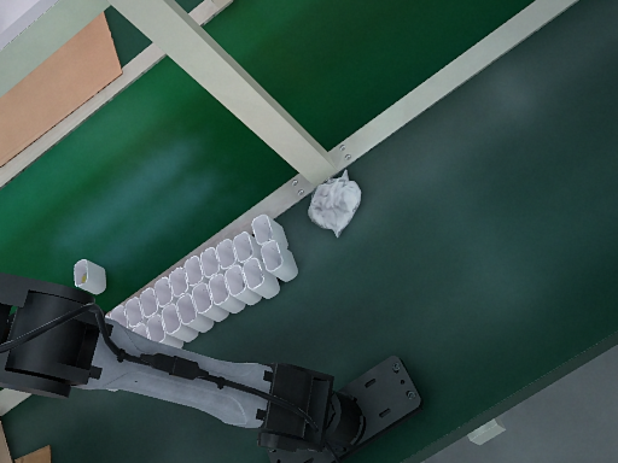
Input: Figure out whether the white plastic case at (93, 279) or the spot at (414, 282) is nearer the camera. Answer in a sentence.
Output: From the camera's viewpoint, the closer of the spot at (414, 282) and the white plastic case at (93, 279) is the spot at (414, 282).
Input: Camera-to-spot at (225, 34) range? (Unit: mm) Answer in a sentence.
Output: The distance from the camera to the spot at (225, 34) is 1301 millimetres.
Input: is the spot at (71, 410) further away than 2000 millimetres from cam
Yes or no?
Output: no
